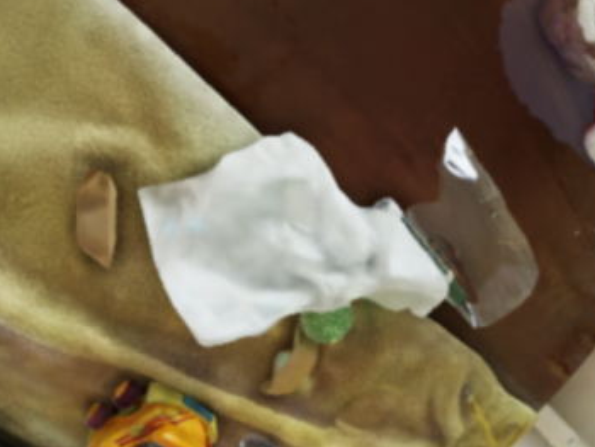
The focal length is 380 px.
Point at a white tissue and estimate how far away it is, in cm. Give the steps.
Position in the image: (323, 248)
Endpoints: (153, 252), (399, 218)
Size in the image = √((399 − 153)² + (252 − 218)²) = 248 px
Physical size ≈ 15.9 cm
Depth = focal length × physical size / size in the image = 380 × 15.9 / 248 = 24.4 cm
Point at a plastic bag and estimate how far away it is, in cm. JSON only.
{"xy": [480, 276], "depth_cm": 26.9}
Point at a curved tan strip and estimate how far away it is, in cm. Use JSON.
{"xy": [301, 362], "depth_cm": 27.0}
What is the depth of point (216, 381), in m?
0.266
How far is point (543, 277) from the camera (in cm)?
35.2
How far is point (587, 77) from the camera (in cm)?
25.4
